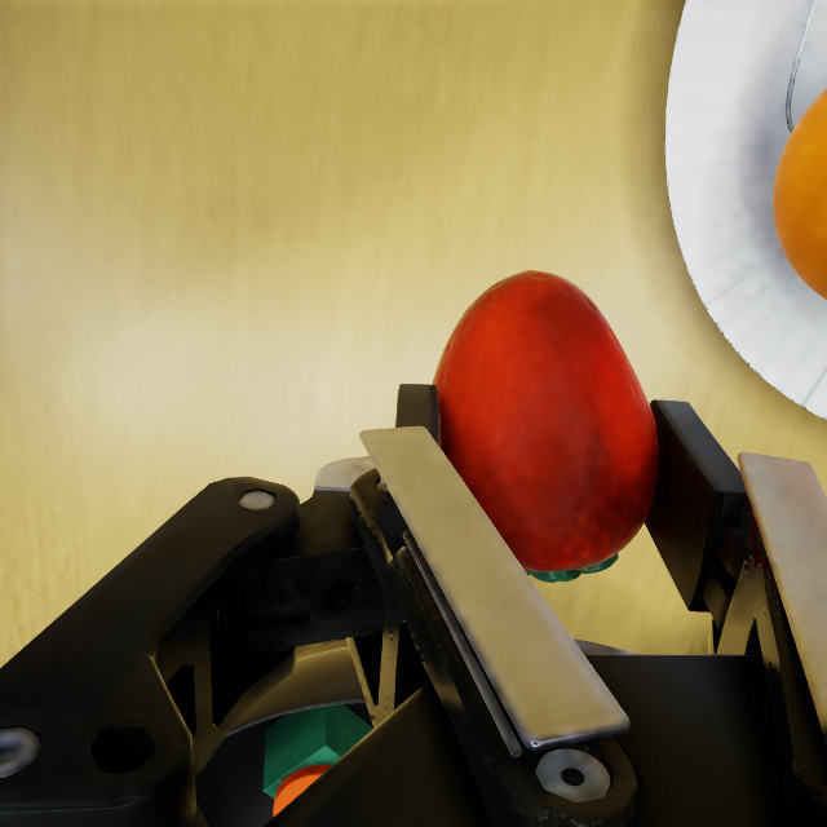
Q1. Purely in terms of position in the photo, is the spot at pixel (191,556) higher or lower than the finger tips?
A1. In the photo, the spot at pixel (191,556) appears lower than the finger tips.

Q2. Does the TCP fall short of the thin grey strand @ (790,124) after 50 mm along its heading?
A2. yes

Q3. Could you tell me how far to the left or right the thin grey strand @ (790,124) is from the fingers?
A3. 86 mm right, approximately.

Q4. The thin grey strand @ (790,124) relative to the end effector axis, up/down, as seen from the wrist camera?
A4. Should be 44 mm up.

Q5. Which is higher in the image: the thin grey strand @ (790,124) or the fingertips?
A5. The thin grey strand @ (790,124) is higher in the image.

